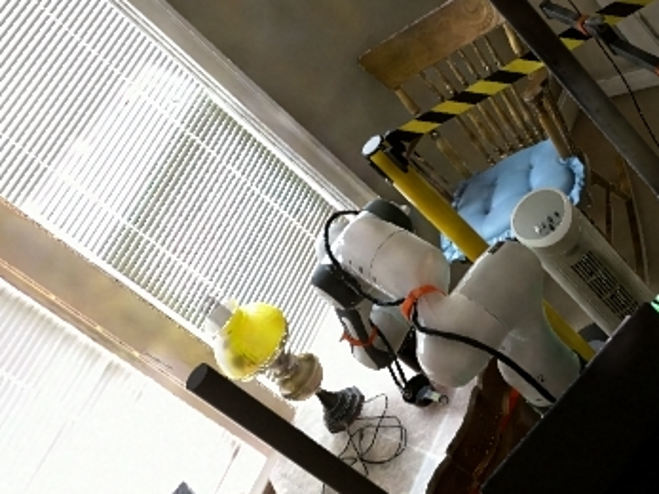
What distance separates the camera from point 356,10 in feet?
10.360

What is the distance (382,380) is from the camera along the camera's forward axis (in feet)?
8.542

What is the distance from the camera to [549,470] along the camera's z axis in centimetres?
130.0

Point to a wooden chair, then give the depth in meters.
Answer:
[452,27], 2.983 meters

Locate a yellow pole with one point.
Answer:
[373, 151]

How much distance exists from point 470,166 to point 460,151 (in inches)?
2.54

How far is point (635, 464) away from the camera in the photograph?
1.335 m

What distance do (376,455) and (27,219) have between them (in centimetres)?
102.8

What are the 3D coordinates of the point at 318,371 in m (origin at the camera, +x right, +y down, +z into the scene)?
(-0.027, 0.311, 2.523)

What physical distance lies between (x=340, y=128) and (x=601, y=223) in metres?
0.922

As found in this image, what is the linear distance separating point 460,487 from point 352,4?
1.581m

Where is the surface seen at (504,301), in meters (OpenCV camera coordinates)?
(0.266, 0.082, 1.514)

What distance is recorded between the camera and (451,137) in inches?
132.23

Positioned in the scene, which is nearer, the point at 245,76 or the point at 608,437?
the point at 608,437

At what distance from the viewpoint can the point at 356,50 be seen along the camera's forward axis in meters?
3.145

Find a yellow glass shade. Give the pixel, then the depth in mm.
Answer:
(245, 329), 2412 mm

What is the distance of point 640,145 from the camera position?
125.0 centimetres

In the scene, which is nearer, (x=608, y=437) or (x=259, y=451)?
(x=608, y=437)

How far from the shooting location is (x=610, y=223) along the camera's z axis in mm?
2926
